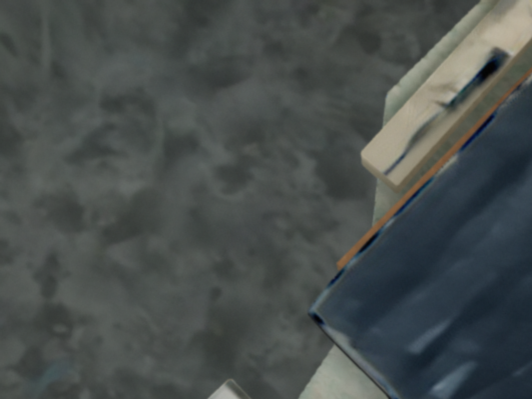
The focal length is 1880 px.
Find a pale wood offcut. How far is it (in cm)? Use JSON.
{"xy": [448, 104], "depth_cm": 111.8}
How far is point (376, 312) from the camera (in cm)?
105.6
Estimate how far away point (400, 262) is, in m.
1.066
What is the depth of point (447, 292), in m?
1.054
